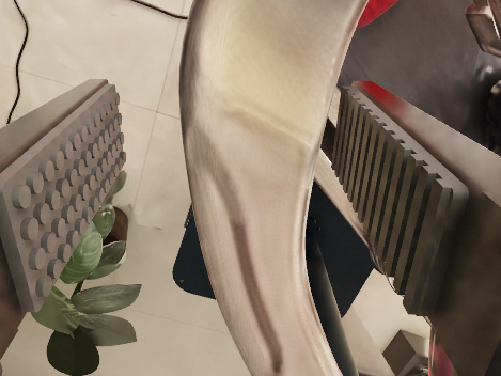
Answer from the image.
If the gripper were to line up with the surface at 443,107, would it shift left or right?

right

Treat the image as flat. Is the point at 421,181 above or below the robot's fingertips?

below

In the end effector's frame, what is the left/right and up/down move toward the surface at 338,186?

right: 7.7 centimetres / down: 10.1 centimetres

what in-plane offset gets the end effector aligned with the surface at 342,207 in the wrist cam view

right: 8.2 centimetres / down: 11.8 centimetres

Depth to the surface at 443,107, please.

27.8 centimetres

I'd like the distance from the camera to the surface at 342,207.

29.4 centimetres

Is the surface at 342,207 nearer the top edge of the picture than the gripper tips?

no

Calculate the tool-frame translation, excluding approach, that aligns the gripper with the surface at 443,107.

right: 14.8 centimetres / down: 4.7 centimetres

